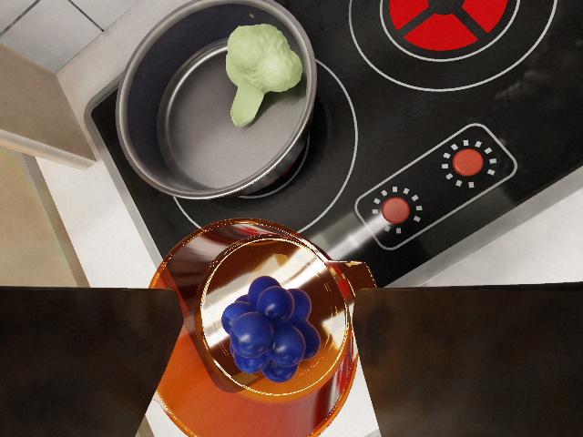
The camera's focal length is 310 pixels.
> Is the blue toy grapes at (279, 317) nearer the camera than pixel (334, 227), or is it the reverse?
blue toy grapes at (279, 317)
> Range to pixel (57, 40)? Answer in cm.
19.2
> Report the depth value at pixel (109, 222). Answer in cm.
18.4
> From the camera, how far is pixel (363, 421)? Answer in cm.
13.9
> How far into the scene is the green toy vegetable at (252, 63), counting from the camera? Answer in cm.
13.6
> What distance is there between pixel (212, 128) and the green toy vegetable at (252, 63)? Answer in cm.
4.6
